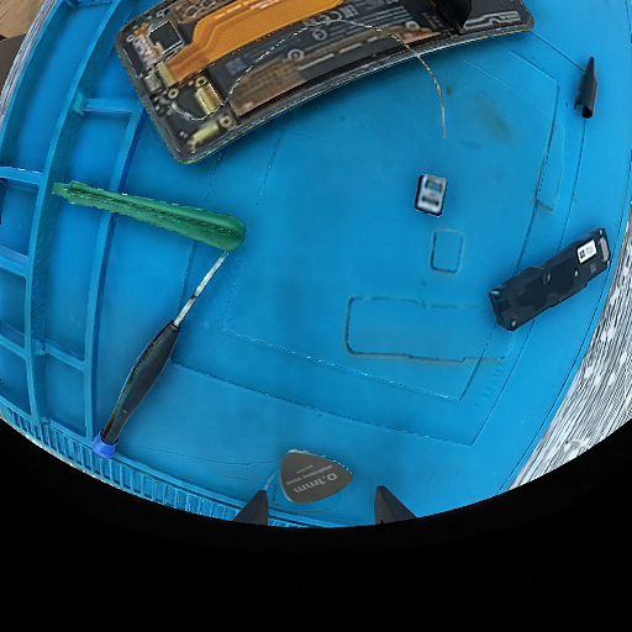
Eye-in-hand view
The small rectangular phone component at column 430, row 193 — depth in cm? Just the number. 10.3
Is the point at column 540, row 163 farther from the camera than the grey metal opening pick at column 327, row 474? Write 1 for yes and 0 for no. 0
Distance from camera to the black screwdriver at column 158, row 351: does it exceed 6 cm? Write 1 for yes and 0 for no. 1
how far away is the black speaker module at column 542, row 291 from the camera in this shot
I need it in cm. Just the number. 10.8
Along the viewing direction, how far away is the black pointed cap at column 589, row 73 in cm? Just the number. 8.1
